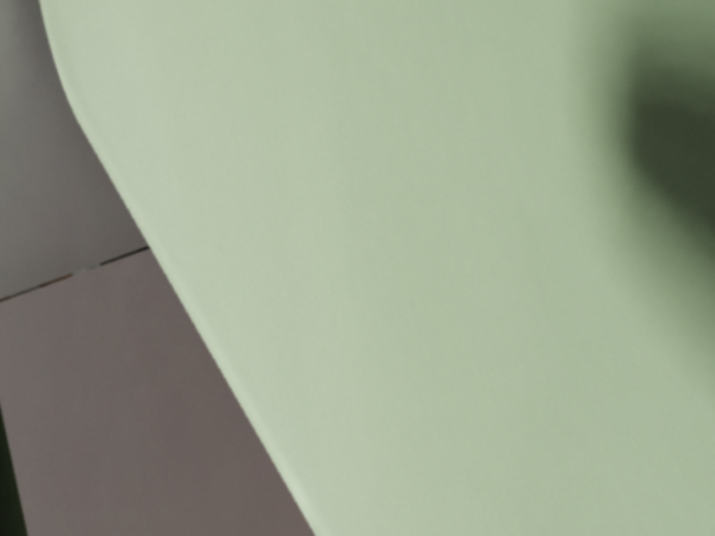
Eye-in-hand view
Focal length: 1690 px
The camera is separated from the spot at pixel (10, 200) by 19.8 inches.
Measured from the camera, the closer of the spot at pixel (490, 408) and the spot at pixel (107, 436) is the spot at pixel (490, 408).
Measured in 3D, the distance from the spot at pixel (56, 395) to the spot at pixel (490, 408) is 14.2 inches.
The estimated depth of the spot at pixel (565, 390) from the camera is 7.4 inches.
